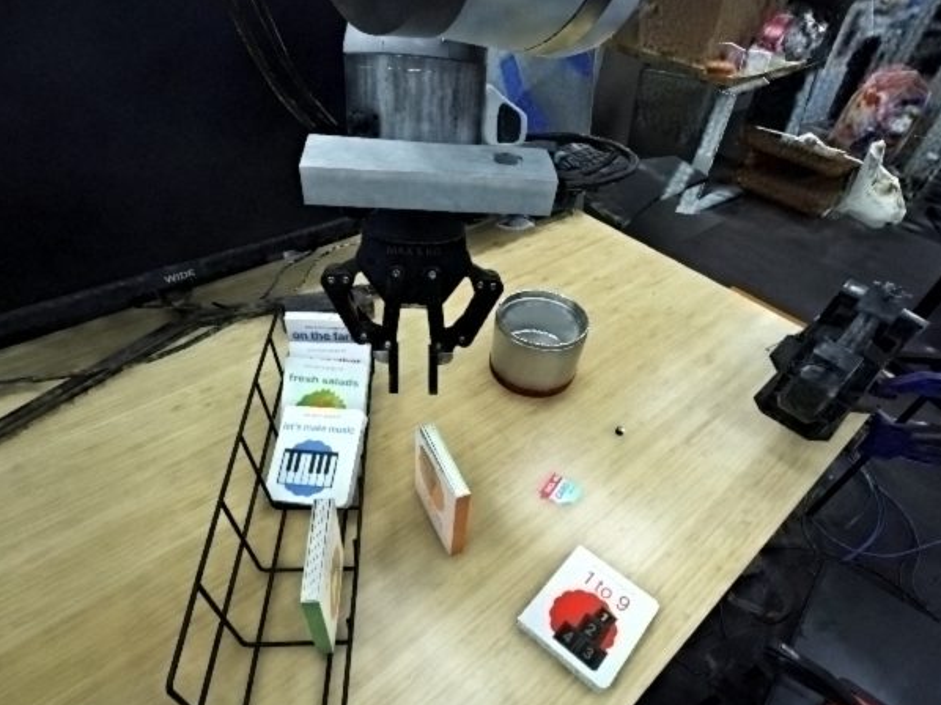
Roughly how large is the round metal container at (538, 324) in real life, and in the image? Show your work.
True span ≈ 14.3 cm
Opposite edges: (527, 396), (548, 291)
Apparent span = √((548 - 527)² + (396 - 291)²) = 107 px
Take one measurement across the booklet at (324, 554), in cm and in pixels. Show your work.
True span ≈ 11.6 cm
Opposite edges: (315, 646), (330, 497)
Apparent span = √((330 - 315)² + (646 - 497)²) = 150 px
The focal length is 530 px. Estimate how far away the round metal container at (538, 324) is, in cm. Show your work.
Depth = focal length · true span / apparent span = 530 · 14.3 / 107 = 70.8 cm
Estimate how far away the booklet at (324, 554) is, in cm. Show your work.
Depth = focal length · true span / apparent span = 530 · 11.6 / 150 = 41.0 cm
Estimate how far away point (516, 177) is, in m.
0.273
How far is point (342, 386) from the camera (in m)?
0.567
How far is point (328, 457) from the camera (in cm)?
52.3
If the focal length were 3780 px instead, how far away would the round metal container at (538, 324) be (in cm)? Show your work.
Depth = focal length · true span / apparent span = 3780 · 14.3 / 107 = 505.2 cm
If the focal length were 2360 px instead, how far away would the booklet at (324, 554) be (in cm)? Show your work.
Depth = focal length · true span / apparent span = 2360 · 11.6 / 150 = 182.5 cm
